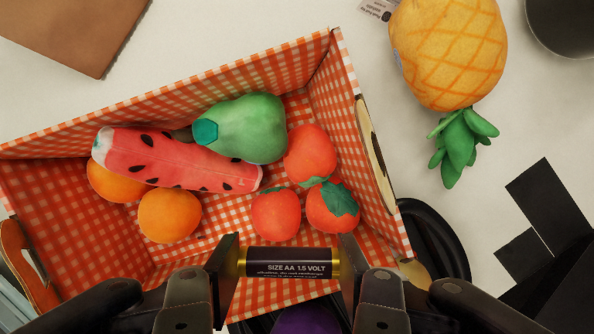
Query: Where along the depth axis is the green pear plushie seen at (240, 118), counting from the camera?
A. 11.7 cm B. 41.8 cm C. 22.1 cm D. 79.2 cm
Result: C.
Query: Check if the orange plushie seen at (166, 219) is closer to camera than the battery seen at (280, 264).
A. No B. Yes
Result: A.
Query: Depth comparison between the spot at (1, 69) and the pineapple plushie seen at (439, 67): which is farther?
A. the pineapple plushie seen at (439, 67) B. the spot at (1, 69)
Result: B.
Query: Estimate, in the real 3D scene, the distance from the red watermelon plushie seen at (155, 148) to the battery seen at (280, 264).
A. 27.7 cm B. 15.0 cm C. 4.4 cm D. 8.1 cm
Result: B.
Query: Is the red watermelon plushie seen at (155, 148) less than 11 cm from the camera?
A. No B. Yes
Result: A.
